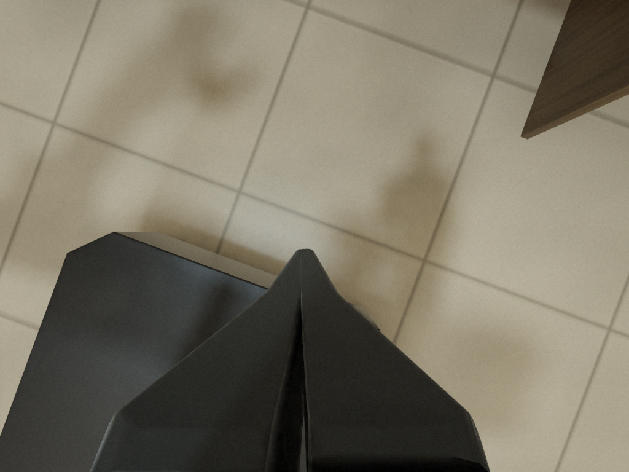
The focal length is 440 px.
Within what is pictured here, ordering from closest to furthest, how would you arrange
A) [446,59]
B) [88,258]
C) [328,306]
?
[328,306], [88,258], [446,59]

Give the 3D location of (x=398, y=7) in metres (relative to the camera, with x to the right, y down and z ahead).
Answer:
(0.192, -0.520, 0.991)

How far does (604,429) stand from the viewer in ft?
3.270

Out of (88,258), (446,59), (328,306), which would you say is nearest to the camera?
(328,306)

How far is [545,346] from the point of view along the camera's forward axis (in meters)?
0.996

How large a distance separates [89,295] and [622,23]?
1008 millimetres

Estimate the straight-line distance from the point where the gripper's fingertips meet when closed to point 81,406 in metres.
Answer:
0.784

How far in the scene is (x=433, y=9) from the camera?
3.251ft

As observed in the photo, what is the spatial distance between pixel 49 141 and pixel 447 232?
930 millimetres

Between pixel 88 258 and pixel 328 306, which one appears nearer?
pixel 328 306

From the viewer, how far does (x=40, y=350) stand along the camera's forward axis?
0.741 meters

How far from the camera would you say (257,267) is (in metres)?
0.995

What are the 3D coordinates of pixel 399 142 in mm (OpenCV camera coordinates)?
(194, -213, 993)

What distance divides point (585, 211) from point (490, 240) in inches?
8.91

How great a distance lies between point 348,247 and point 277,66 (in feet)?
1.453

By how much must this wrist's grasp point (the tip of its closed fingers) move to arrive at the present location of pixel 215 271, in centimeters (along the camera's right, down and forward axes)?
(-16.4, 5.1, 61.5)

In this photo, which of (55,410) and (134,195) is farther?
(134,195)

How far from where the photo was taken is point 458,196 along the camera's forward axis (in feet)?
3.260

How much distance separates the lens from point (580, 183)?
99.3 centimetres

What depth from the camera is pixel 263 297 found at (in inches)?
3.37

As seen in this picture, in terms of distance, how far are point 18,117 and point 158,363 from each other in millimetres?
682

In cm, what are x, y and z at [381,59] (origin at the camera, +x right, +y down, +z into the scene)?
(15.1, -40.1, 99.2)

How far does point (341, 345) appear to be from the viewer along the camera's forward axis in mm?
67

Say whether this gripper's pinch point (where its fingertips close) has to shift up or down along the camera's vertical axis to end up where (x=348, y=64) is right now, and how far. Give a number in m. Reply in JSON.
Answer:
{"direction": "up", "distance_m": 0.399}

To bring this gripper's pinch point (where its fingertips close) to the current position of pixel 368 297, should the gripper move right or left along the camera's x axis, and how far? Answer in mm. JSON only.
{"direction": "right", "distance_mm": 125}

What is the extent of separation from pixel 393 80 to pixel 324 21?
205mm

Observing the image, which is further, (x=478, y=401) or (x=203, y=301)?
(x=478, y=401)
